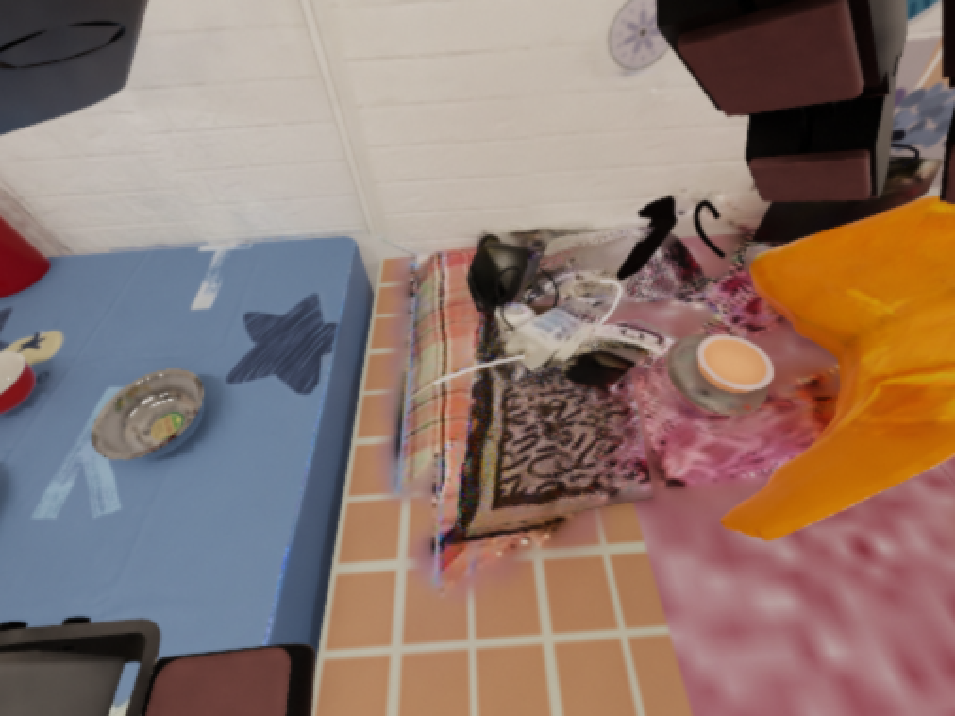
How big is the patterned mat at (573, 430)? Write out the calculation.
Actual size ≈ 28.2 cm
Opposite edges: (464, 449), (639, 419)
Apparent size = √((639 - 464)² + (449 - 419)²) = 178 px
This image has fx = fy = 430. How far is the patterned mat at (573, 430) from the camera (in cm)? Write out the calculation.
Depth = focal length × actual size / apparent size = 430 × 28.2 / 178 = 68.1 cm
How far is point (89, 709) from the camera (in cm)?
6.7
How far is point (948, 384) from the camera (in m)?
0.549
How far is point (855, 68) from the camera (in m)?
0.074
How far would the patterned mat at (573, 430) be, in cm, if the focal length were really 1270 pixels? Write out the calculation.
Depth = focal length × actual size / apparent size = 1270 × 28.2 / 178 = 201.2 cm
